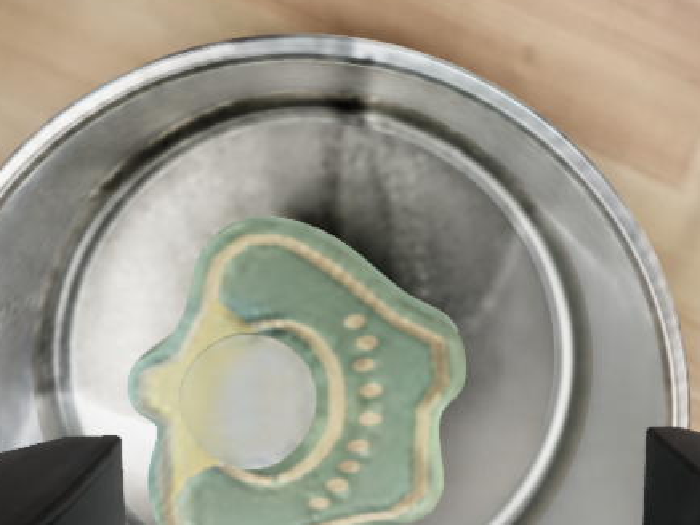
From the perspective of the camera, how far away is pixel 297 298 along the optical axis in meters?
0.093

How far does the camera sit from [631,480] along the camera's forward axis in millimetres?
100

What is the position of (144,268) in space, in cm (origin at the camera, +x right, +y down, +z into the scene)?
(-3.2, 0.1, 11.8)

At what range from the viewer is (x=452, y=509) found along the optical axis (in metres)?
0.124

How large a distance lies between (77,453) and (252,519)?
1.30 inches

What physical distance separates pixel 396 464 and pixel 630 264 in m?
0.039

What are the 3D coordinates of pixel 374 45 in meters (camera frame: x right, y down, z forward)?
(0.003, -0.025, 0.084)

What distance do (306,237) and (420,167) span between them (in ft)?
0.100

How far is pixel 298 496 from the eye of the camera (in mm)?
98

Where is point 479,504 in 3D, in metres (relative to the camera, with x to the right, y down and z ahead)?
(0.022, 0.040, 0.124)

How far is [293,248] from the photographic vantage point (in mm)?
92

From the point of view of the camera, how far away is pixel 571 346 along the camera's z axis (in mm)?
119

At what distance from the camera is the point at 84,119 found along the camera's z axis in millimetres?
86

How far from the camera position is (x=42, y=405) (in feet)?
0.389

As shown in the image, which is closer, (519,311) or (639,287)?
(639,287)

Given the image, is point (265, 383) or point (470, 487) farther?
point (470, 487)

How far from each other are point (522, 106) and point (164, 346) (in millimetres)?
53

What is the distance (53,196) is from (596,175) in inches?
2.78

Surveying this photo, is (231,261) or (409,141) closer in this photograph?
(231,261)

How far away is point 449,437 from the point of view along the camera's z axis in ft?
0.399
